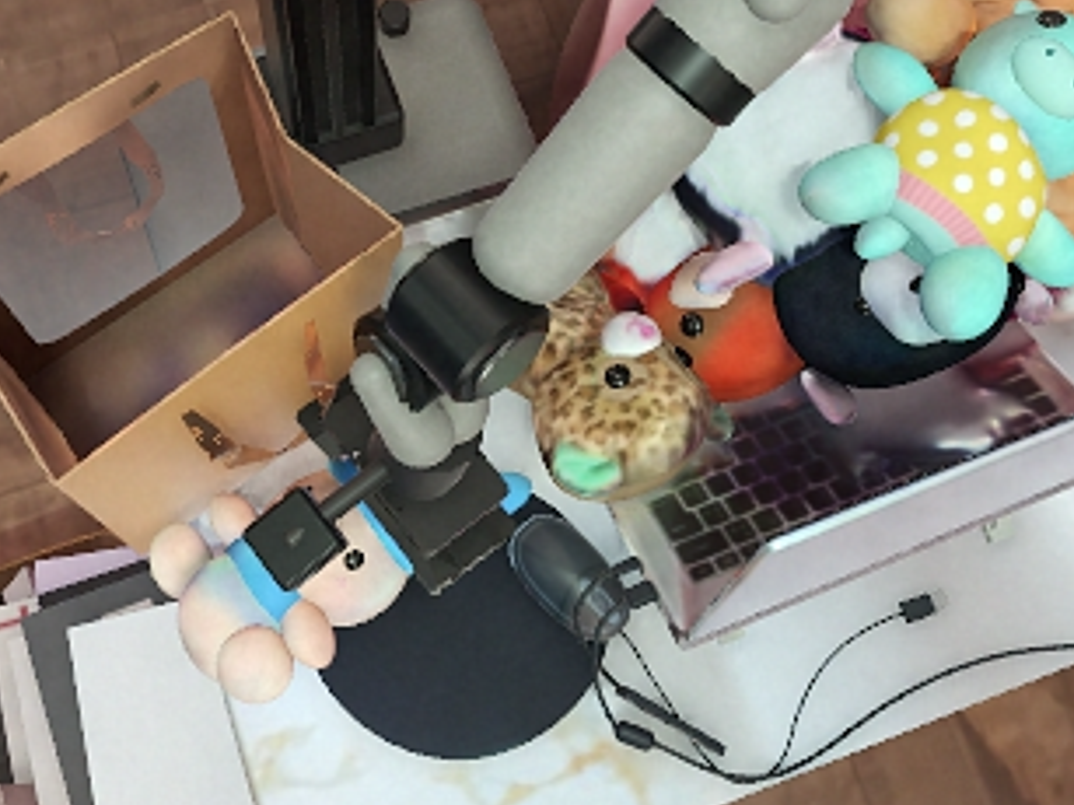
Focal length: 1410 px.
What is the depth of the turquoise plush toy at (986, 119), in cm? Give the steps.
True span ≈ 17.2 cm
Edges: (920, 283), (1034, 4)
Apparent span = √((1034 - 920)² + (283 - 4)²) = 301 px
Depth = focal length · true span / apparent span = 1410 · 17.2 / 301 = 80.6 cm
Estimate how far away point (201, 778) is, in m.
1.343
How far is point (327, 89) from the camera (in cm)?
149.8
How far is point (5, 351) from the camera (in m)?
0.930
